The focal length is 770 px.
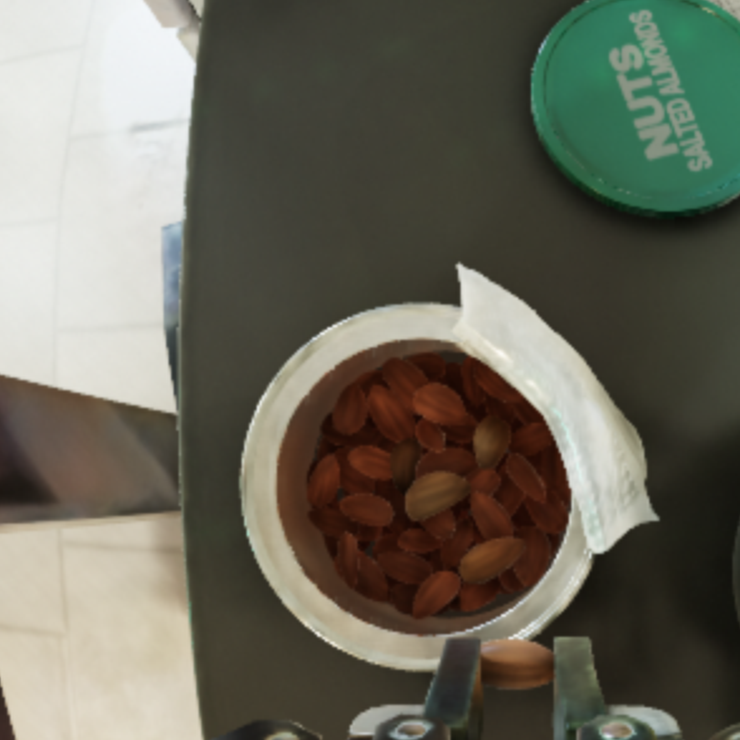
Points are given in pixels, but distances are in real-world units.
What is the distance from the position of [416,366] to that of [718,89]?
13.7cm

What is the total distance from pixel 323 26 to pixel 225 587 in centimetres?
19.7

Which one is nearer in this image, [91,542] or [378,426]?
[378,426]

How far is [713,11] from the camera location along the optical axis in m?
0.230

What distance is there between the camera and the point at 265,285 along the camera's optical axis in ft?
0.832

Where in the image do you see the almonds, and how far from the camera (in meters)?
(363,471), 0.214 meters

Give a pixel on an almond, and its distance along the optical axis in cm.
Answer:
(514, 670), 14.0 cm

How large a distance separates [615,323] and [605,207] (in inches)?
1.52

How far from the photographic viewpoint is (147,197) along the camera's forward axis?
3.596 ft

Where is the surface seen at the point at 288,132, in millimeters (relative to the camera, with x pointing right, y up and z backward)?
(-30, 82, -260)

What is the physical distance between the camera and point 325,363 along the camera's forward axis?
184mm

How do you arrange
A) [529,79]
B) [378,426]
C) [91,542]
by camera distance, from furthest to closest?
[91,542] → [529,79] → [378,426]

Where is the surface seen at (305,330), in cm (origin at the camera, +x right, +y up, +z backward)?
(-2.1, 1.2, -24.9)

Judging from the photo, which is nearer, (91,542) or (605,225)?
(605,225)

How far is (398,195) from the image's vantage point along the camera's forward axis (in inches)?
9.84

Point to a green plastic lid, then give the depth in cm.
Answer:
(612, 101), 23.4 cm

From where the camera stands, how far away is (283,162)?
259mm

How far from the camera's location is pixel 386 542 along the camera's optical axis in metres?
0.220

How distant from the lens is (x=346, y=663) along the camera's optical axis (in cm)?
23.3

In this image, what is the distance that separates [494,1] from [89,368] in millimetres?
945
